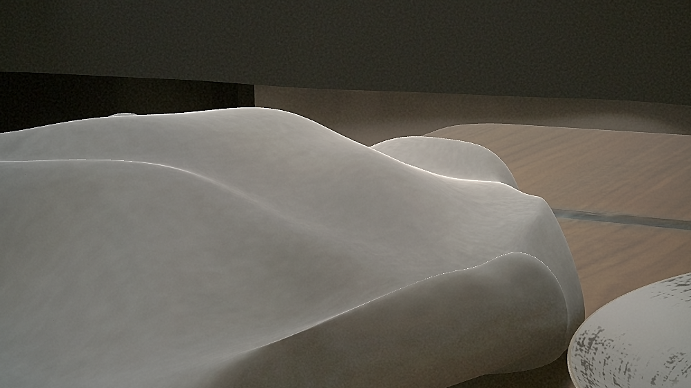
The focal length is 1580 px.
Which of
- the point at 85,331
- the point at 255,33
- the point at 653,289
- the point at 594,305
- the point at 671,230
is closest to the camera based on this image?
the point at 85,331

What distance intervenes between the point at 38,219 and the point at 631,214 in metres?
0.322

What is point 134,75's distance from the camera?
2.265 m

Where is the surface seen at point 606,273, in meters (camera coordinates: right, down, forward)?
(0.091, 0.028, 0.548)

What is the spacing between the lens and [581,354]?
0.394 m

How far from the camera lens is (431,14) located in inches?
80.26

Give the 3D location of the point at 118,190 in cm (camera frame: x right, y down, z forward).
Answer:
(-5.7, -0.1, 39.3)

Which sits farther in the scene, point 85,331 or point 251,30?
point 251,30

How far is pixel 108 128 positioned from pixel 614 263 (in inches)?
8.29

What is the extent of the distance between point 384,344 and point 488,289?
0.031 metres

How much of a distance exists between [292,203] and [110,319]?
0.078 meters

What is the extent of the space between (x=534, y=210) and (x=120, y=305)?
0.141 meters

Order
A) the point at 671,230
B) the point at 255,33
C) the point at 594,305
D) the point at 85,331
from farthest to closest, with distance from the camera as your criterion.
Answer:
the point at 255,33, the point at 671,230, the point at 594,305, the point at 85,331

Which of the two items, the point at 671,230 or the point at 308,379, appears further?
the point at 671,230

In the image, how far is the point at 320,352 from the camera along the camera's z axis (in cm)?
37.4

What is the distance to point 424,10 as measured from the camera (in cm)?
204.1

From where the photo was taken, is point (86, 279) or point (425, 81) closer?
point (86, 279)

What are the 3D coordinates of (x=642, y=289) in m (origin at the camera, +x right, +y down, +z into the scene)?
(0.085, 0.027, 0.452)

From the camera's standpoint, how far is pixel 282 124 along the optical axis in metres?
0.457

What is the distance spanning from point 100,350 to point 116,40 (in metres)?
1.946

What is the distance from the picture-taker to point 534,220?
0.446 m

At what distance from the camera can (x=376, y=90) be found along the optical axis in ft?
6.846

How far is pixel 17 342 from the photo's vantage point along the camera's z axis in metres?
0.356
